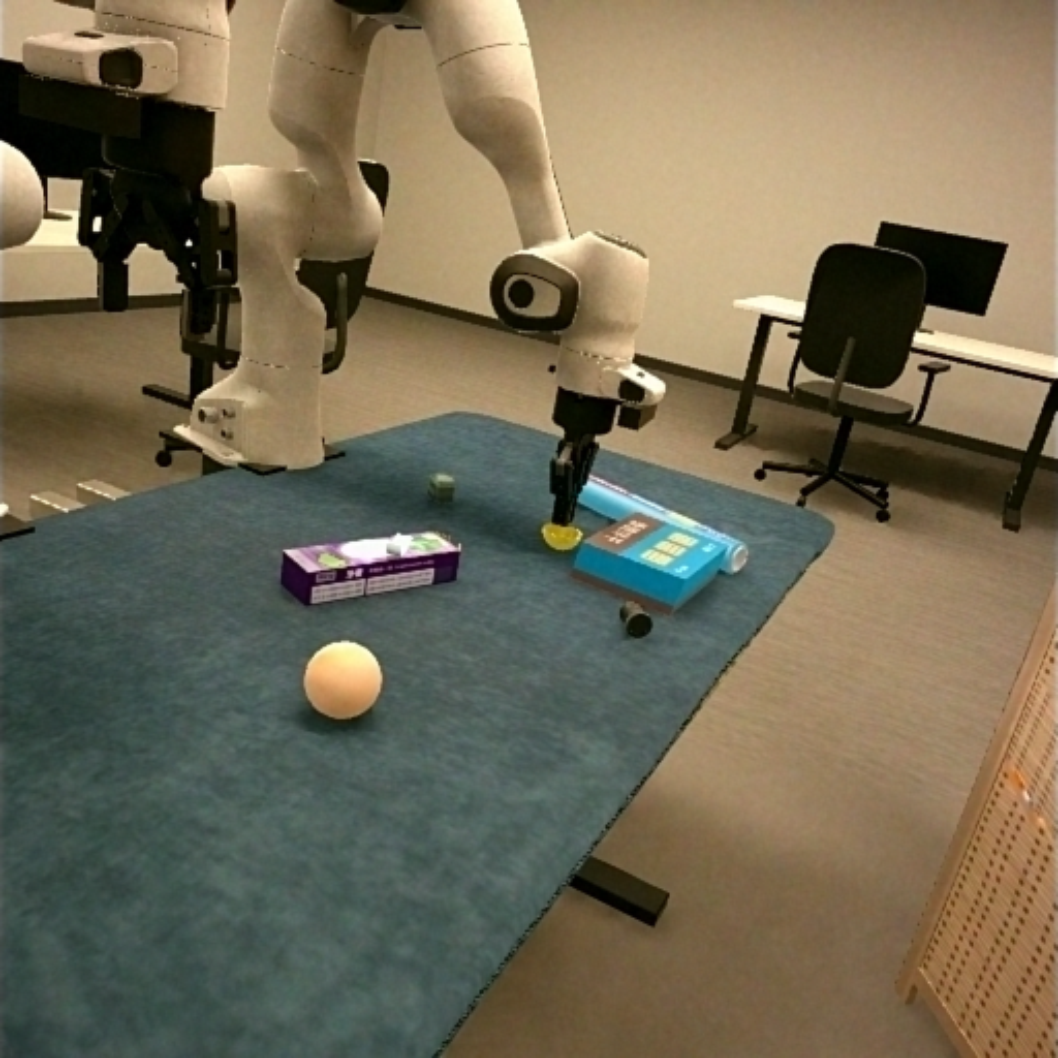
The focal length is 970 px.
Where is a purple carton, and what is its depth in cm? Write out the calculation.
Location: (300, 569)
Edge pixels: (281, 579), (458, 557)
Span in the image = sqrt((458 - 281)**2 + (579 - 557)**2) = 178 px
True span ~ 19.4 cm
Distance from the camera = focal length * true span / span in the image = 970 * 19.4 / 178 = 105.7 cm
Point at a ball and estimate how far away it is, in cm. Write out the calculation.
Location: (348, 685)
Edge pixels: (316, 707), (370, 653)
Span in the image = sqrt((370 - 316)**2 + (707 - 653)**2) = 76 px
True span ~ 6.0 cm
Distance from the camera = focal length * true span / span in the image = 970 * 6.0 / 76 = 76.6 cm
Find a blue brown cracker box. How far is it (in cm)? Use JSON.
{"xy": [612, 554], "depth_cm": 111.4}
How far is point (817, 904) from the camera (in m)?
1.810
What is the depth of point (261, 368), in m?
1.299
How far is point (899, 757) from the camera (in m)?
2.365
